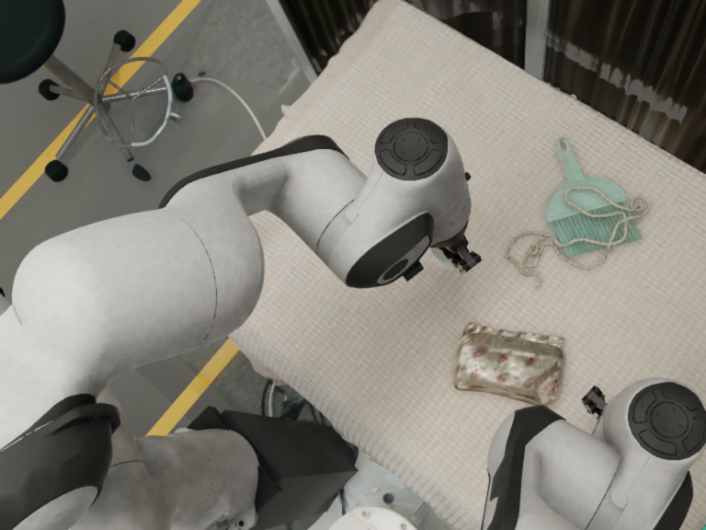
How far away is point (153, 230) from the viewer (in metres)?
0.502

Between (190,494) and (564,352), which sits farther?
(564,352)

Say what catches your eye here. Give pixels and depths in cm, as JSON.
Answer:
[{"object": "shiny spotted packet", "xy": [501, 351], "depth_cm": 103.8}, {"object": "beige twisted cord", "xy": [581, 210], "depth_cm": 107.2}]

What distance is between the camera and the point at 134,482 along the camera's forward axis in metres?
0.760

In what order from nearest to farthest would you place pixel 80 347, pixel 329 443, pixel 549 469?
pixel 80 347
pixel 549 469
pixel 329 443

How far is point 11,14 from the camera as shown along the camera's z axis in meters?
1.700

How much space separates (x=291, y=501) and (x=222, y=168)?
823 mm

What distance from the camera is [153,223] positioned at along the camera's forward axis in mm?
509

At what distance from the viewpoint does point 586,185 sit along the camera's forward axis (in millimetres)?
1089

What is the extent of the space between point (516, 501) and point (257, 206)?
1.174 feet

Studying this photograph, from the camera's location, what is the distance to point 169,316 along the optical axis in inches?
19.29

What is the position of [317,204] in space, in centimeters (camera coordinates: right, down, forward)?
(-3.5, -6.0, 72.7)

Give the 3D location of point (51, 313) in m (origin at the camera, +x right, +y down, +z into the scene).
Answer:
(-0.187, 0.030, 0.452)

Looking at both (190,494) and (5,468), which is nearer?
(5,468)

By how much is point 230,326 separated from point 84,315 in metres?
0.126

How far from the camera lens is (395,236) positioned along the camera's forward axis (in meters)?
0.709

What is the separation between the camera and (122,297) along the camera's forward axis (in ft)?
1.521

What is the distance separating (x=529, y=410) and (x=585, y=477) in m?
0.081
